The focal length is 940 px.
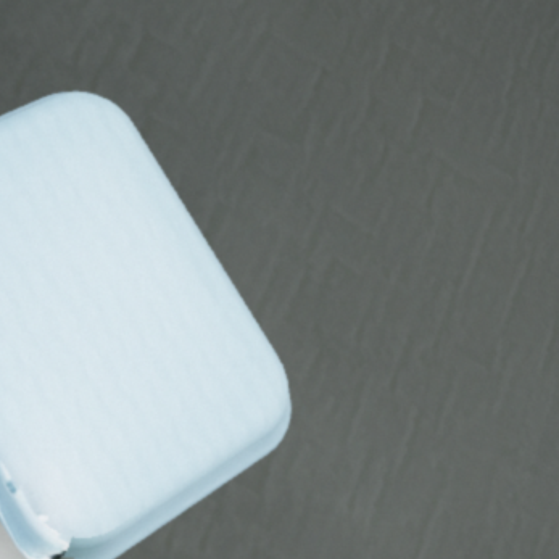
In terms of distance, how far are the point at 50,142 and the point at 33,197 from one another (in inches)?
1.99

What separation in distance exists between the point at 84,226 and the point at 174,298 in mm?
92

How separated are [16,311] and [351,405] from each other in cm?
146.6

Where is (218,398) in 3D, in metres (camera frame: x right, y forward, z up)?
(-0.051, 0.766, -0.099)

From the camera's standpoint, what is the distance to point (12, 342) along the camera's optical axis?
716 millimetres

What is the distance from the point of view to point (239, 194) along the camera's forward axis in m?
2.167

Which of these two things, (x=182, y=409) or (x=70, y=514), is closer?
(x=70, y=514)

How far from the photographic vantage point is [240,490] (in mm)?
1961

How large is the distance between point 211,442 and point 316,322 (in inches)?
55.10

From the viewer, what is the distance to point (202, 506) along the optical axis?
6.295 ft

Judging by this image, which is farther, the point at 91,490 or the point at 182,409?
the point at 182,409

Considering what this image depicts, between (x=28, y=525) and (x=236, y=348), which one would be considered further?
(x=236, y=348)

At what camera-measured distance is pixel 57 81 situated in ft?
6.823

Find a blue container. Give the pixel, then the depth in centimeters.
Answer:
[29,297], 73.2 centimeters

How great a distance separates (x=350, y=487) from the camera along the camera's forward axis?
6.753 feet

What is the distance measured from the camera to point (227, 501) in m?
1.943

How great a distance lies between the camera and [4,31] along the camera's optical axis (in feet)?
6.783

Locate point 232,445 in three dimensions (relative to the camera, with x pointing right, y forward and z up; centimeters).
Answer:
(-3.9, 76.6, -13.8)
